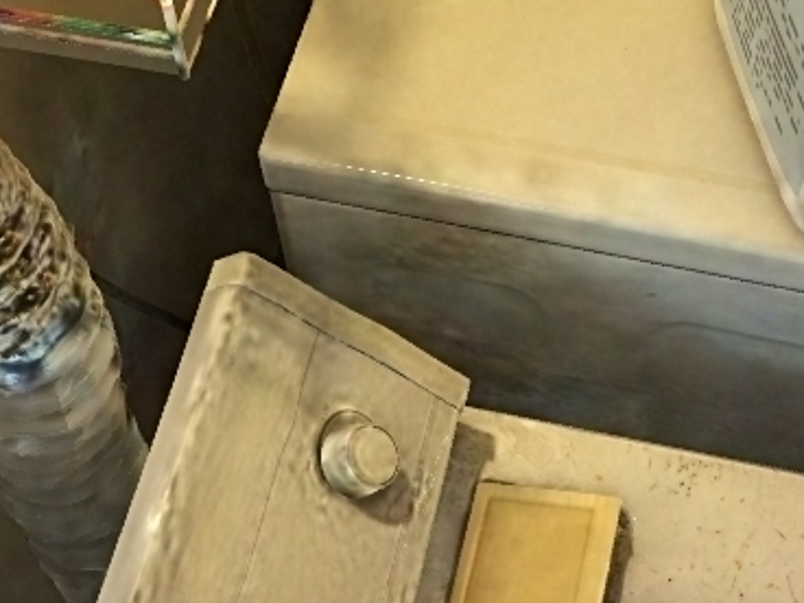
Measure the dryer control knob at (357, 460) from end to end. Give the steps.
Physical size ≈ 4.3 cm
Edge pixels: (321, 460), (399, 460)
Size in the image = 399 − 321 = 78 px
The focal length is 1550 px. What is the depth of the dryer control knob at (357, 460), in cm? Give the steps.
Depth = focal length × physical size / size in the image = 1550 × 4.3 / 78 = 85.4 cm
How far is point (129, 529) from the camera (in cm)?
79.5
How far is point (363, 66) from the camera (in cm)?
101.5
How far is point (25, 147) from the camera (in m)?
1.269
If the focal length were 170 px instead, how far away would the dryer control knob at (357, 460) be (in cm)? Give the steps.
Depth = focal length × physical size / size in the image = 170 × 4.3 / 78 = 9.4 cm
